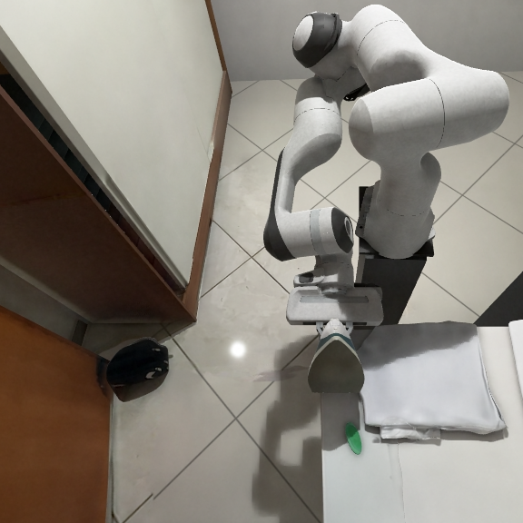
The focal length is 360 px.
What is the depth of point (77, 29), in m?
0.969
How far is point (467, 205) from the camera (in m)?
2.136
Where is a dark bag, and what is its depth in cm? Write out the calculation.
Position in the image: (146, 371)
Endpoints: (127, 346), (151, 391)
Apparent size = √((151 − 127)² + (391 − 346)²) = 51 px
Physical size ≈ 23.3 cm
Depth = focal length × physical size / apparent size = 360 × 23.3 / 51 = 164.5 cm
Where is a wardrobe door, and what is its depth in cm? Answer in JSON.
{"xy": [106, 74], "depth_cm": 110.0}
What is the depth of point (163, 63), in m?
1.516
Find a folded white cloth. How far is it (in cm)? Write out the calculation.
Position in the image: (427, 363)
Endpoints: (425, 322), (434, 436)
Apparent size = √((434 − 425)² + (436 − 322)²) = 114 px
Physical size ≈ 23.7 cm
Depth = focal length × physical size / apparent size = 360 × 23.7 / 114 = 74.8 cm
